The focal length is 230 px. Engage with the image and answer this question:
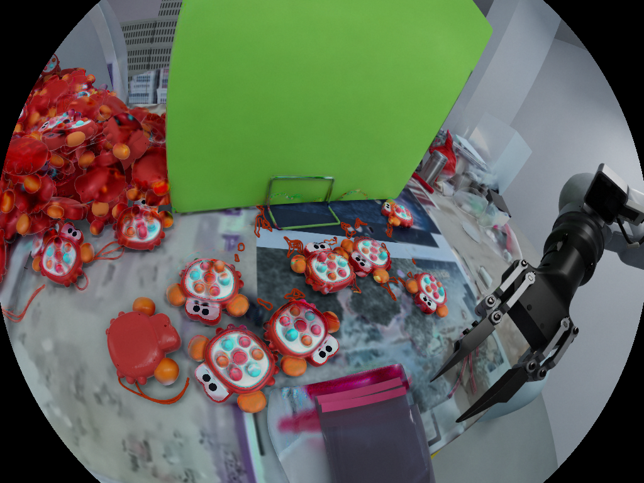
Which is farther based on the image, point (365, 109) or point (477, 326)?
point (365, 109)

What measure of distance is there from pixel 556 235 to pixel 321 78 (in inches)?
14.79

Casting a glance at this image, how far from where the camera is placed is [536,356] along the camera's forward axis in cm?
9.3

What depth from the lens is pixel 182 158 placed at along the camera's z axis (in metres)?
0.291

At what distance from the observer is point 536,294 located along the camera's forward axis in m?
0.118

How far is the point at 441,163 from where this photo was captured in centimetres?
88.0

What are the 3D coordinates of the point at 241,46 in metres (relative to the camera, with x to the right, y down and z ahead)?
(-0.106, -0.257, 0.206)

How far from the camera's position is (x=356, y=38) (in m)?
0.252

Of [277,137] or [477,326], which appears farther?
[277,137]

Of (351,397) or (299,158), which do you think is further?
(299,158)

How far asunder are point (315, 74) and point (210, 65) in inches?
6.22

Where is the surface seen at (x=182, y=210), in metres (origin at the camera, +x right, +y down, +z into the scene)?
(-0.258, -0.057, 0.359)

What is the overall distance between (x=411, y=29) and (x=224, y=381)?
0.596 meters

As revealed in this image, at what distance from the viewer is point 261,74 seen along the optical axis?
0.251 m

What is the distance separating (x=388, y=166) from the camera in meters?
0.529

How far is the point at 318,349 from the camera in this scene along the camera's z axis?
10.48 inches

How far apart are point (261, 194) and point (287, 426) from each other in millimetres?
390
